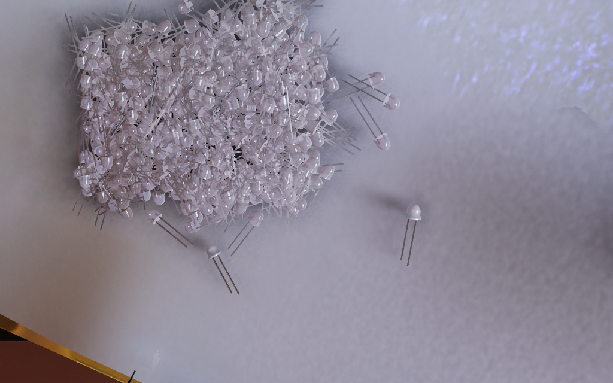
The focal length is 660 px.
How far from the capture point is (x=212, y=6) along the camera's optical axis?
9.65 inches

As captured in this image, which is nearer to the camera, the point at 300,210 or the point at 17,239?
the point at 300,210

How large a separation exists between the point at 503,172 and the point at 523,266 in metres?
0.032

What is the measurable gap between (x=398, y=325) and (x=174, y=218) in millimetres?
97

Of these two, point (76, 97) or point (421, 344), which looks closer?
point (421, 344)

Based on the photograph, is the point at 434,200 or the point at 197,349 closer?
the point at 434,200

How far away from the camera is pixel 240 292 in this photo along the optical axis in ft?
0.853

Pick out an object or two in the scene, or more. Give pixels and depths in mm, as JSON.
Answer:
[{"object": "led", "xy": [413, 211], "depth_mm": 224}]

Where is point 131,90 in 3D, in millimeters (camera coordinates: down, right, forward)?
(-39, -67, 253)

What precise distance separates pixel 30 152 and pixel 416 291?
174mm

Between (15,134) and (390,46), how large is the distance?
167 mm

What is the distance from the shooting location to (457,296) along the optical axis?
23.0 centimetres

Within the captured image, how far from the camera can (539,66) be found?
0.210m

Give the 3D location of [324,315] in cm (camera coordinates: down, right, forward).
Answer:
(4.7, 0.7, 24.9)

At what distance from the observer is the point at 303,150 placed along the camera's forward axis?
235 mm

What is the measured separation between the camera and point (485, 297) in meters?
0.227

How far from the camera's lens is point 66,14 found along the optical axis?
0.259m

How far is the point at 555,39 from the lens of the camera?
0.207 m
